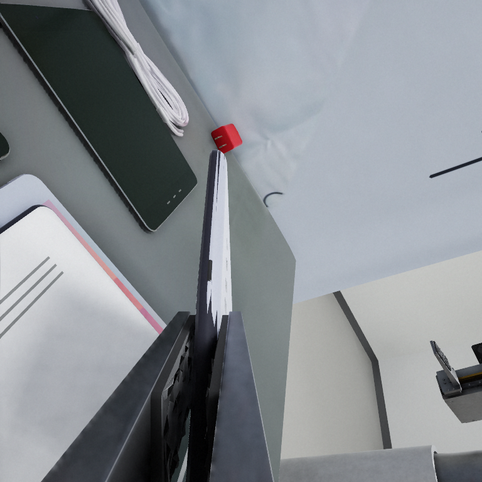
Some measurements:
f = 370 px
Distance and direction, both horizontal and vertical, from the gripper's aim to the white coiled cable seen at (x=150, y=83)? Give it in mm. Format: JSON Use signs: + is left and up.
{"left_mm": 94, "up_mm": 189}
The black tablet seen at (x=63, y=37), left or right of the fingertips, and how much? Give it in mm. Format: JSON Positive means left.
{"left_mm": 142}
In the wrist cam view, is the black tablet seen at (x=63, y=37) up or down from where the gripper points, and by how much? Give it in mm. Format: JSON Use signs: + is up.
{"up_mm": 191}
